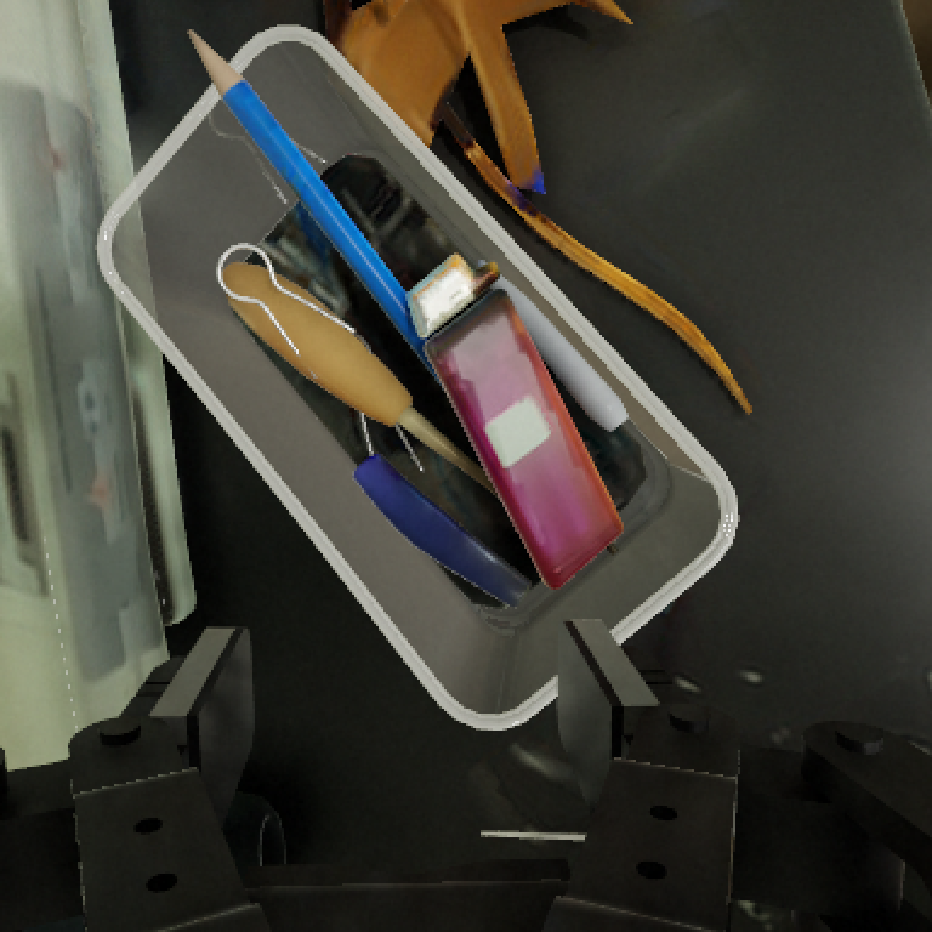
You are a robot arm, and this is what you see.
Out of the wooden handled awl at x=391, y=404 and the blue pencil at x=251, y=110, the TCP is closer to the wooden handled awl.
The sideways correction needed to align the end effector with the blue pen cap at x=430, y=518 is 0.7 cm right.
In the photo, the surface at x=855, y=447 is found to the right of the gripper.
Distance from the fingertips to the surface at x=768, y=314: 14.6 cm.
